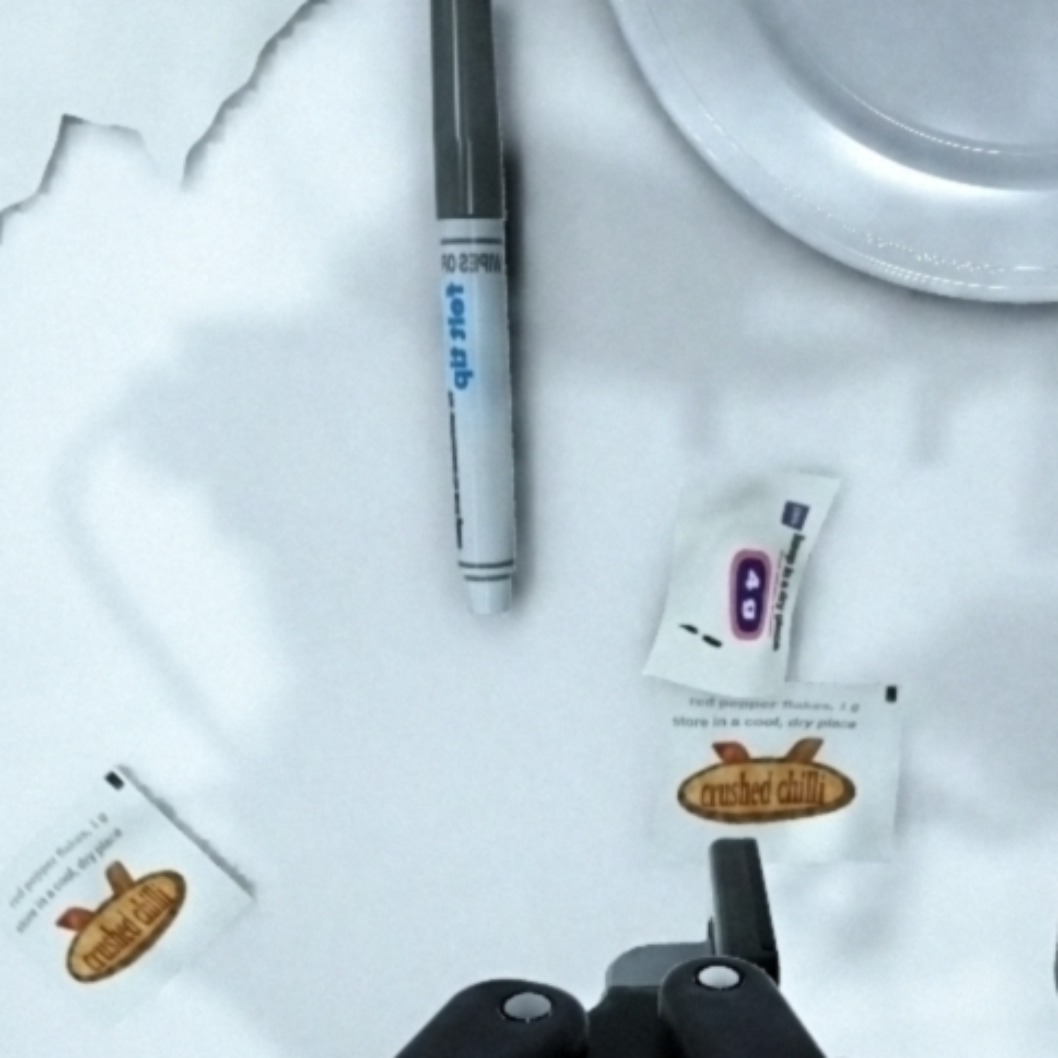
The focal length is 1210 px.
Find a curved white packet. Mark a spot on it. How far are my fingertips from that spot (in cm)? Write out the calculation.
Where the fingertips would meet: at (904, 902), depth ≈ 16.9 cm
Curved white packet: at (720, 543), depth ≈ 27.7 cm
Ahead = object depth - fingertip depth = 27.7 - 16.9 = 10.8 cm
Right of the fingertips ≈ -1.9 cm
Down from the fingertips ≈ -5.7 cm
Straight-line distance = sqrt(ahead^2 + right^2 + down^2) = sqrt(10.8^2 + (-1.9)^2 + (-5.7)^2) = 12.4 cm
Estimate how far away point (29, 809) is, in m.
0.311
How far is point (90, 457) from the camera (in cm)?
28.8
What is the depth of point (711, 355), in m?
0.275
